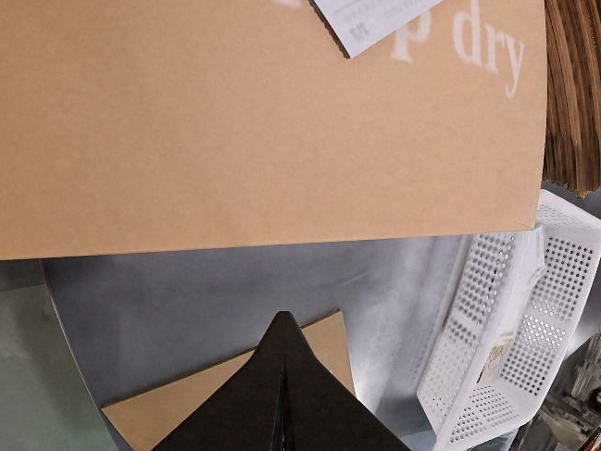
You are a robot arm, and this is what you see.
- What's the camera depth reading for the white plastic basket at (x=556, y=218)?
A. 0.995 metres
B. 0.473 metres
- B
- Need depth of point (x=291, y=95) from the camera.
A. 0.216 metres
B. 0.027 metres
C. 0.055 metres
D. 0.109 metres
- D
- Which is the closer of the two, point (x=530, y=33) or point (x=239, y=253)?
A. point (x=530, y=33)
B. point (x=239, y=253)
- A
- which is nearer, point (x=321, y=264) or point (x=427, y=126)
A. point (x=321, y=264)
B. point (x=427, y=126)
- B
